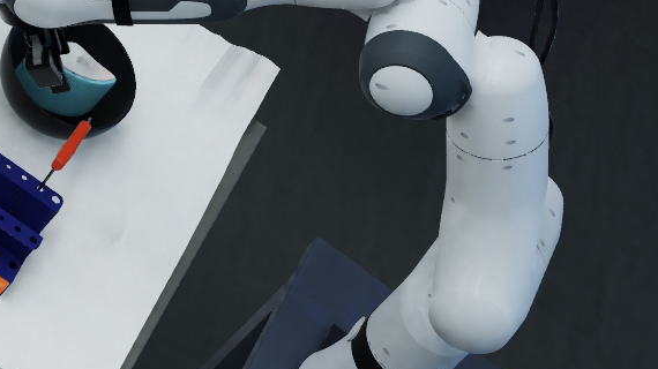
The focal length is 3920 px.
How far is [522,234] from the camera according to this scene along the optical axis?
4251mm

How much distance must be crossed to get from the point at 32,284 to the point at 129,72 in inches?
12.16

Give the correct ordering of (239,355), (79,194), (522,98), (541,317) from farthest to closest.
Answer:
(541,317) → (239,355) → (79,194) → (522,98)

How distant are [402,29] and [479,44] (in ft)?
0.353

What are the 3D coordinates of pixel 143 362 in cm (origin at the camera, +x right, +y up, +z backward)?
(-26.2, -25.3, -554.6)

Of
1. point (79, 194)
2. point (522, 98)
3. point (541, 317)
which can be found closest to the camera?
point (522, 98)

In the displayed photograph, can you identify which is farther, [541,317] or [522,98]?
[541,317]

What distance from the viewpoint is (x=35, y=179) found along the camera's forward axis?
4.364 metres

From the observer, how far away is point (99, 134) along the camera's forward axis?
449.7cm

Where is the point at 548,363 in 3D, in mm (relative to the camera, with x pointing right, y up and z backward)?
(335, -273, -5973)

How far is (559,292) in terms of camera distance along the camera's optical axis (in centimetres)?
607.0

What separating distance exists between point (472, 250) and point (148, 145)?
0.519 m

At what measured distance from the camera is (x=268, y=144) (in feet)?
19.395

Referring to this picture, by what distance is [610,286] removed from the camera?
613.7 cm

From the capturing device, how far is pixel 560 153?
624.3cm

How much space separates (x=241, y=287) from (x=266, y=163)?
24.8 centimetres

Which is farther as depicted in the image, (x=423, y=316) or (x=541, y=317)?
(x=541, y=317)

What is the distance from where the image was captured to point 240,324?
5683 mm

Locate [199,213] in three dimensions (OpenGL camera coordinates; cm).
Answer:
(-15.2, -3.4, -458.1)

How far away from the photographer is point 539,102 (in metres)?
4.167

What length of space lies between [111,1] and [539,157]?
1.630 ft

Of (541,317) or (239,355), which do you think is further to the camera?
(541,317)

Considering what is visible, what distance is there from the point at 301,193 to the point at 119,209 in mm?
1389
